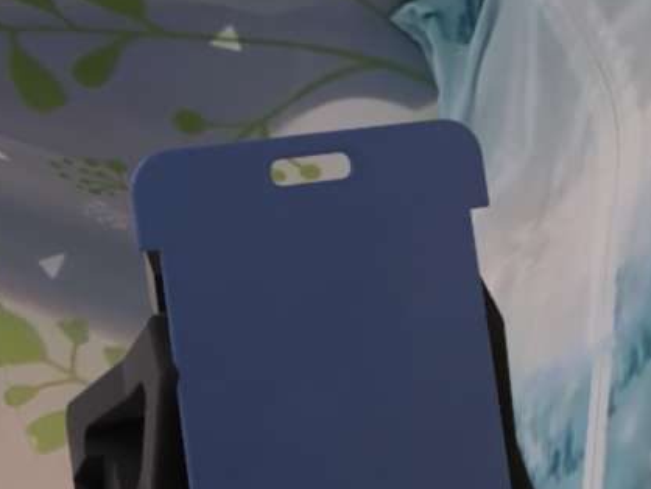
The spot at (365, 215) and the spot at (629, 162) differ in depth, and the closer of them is the spot at (365, 215).
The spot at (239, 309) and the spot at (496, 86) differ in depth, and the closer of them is the spot at (239, 309).
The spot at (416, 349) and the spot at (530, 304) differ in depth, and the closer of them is the spot at (416, 349).
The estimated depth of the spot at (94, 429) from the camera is 0.218 meters.
